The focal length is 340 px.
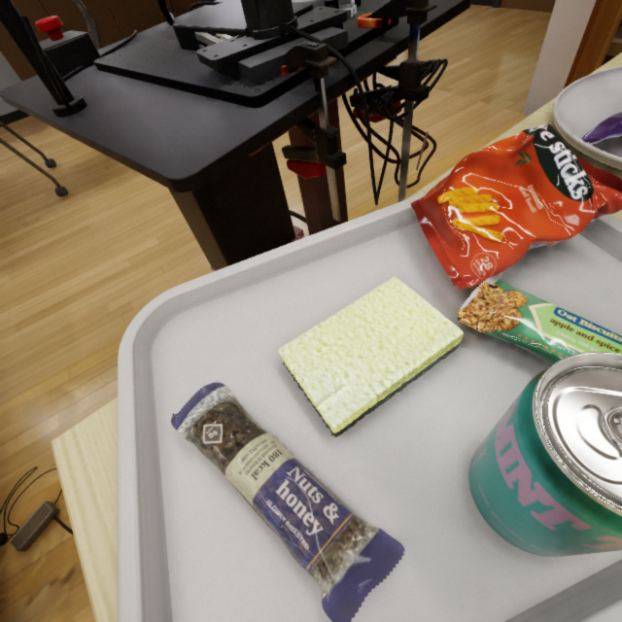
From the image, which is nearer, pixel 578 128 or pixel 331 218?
pixel 578 128

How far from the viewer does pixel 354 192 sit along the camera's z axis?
1.610 m

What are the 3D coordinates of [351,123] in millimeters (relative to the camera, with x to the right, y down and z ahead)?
(244, -1131, 2051)

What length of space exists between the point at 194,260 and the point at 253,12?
1179 mm

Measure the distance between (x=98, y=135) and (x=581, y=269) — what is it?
545mm

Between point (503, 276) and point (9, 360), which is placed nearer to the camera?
point (503, 276)

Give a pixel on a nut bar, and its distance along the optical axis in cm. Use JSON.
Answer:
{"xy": [297, 508], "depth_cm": 17.9}

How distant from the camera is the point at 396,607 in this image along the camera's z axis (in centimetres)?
16.5

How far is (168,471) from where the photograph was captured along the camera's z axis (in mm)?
221

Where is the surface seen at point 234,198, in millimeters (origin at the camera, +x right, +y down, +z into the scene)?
(-222, -326, 985)

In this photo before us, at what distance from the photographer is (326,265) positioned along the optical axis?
0.315 meters

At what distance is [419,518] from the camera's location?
0.608 ft

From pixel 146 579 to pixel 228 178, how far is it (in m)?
0.926

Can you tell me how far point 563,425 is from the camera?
110 millimetres

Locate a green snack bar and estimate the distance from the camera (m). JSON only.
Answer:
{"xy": [556, 337], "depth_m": 0.212}

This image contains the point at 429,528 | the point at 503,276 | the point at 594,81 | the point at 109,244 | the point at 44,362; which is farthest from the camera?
the point at 109,244

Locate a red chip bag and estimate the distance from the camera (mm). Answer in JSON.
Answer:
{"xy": [547, 193], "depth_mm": 255}

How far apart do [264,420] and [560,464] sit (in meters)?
0.171

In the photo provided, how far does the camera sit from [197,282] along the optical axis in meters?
0.305

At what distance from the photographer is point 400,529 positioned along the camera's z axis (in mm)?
184
